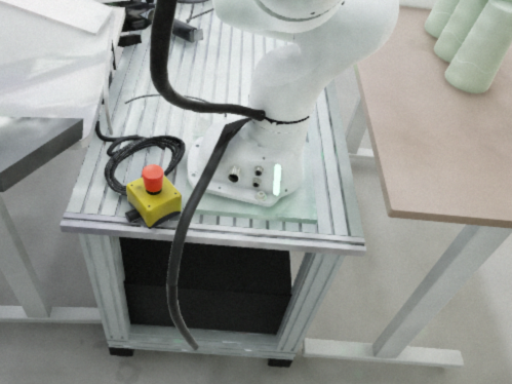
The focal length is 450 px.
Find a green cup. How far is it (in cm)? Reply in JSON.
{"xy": [483, 41], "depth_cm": 82.9}
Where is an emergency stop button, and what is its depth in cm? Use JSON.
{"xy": [153, 193], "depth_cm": 76.6}
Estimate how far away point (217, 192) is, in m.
0.82
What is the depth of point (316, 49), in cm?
62.3
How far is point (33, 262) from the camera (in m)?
1.58
